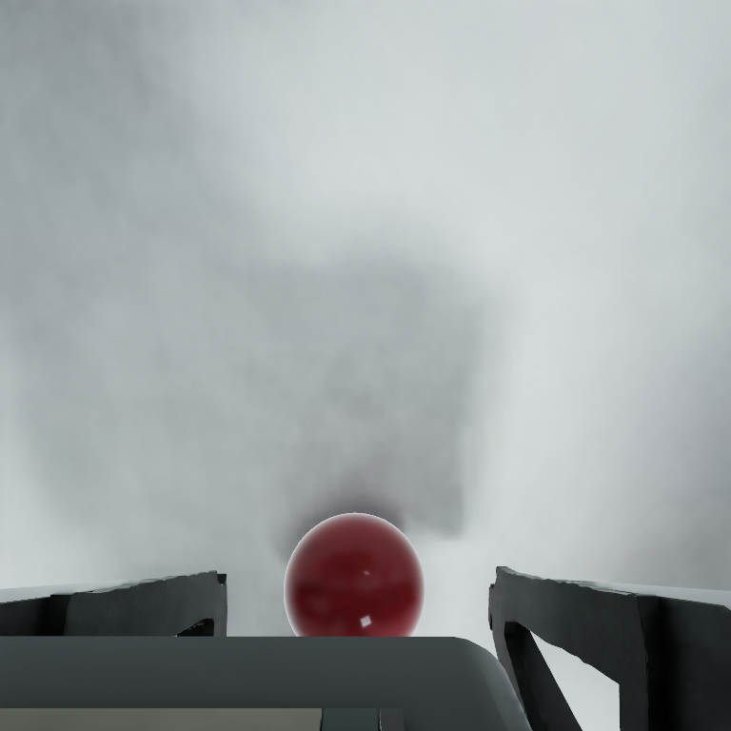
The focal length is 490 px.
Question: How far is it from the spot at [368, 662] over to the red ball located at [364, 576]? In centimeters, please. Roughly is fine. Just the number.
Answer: 7

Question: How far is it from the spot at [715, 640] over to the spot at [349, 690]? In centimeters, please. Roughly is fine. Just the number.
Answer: 4

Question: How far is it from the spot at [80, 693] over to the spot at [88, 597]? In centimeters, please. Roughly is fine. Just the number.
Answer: 3

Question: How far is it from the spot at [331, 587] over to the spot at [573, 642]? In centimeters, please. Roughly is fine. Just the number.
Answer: 5

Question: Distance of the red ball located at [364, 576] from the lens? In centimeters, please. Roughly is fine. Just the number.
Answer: 11

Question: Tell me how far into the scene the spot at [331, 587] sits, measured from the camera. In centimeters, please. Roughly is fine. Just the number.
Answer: 11

